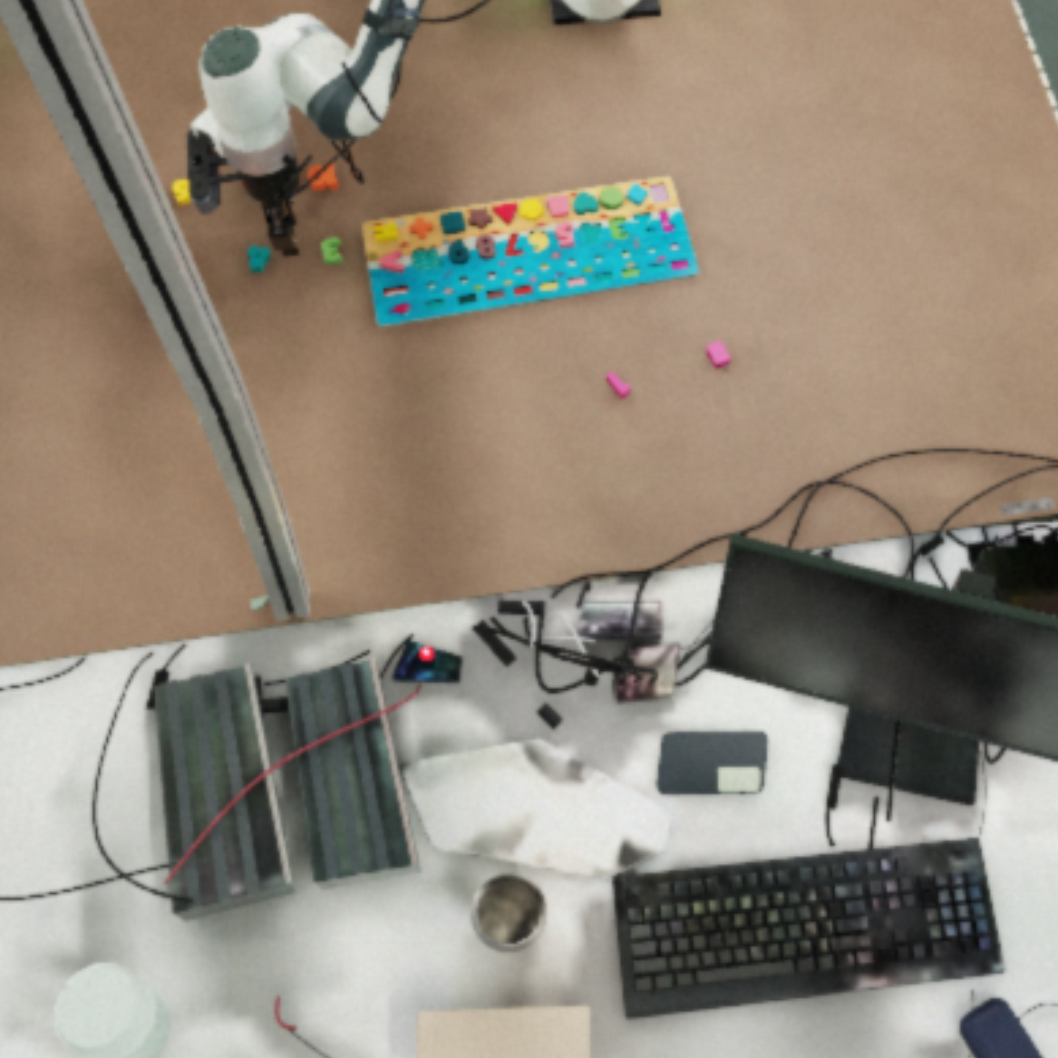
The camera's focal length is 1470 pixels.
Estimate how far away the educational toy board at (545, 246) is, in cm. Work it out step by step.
True size ≈ 44.6 cm
Edges: (370, 275), (684, 224)
Size in pixels = √((684 - 370)² + (275 - 224)²) = 318 px
Depth = focal length · true size / size in pixels = 1470 · 44.6 / 318 = 206.2 cm
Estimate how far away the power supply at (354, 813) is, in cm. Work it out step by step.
True size ≈ 16.3 cm
Edges: (339, 734), (368, 880)
Size in pixels = √((368 - 339)² + (880 - 734)²) = 149 px
Depth = focal length · true size / size in pixels = 1470 · 16.3 / 149 = 160.8 cm
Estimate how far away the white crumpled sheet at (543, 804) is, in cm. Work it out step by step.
True size ≈ 30.8 cm
Edges: (405, 780), (671, 827)
Size in pixels = √((671 - 405)² + (827 - 780)²) = 270 px
Depth = focal length · true size / size in pixels = 1470 · 30.8 / 270 = 167.7 cm
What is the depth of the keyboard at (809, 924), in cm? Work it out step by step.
True size ≈ 41.8 cm
Edges: (617, 948), (992, 903)
Size in pixels = √((992 - 617)² + (948 - 903)²) = 378 px
Depth = focal length · true size / size in pixels = 1470 · 41.8 / 378 = 162.6 cm
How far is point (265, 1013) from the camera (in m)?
1.55
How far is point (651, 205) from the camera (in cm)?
211.6
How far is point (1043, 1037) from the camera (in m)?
1.59
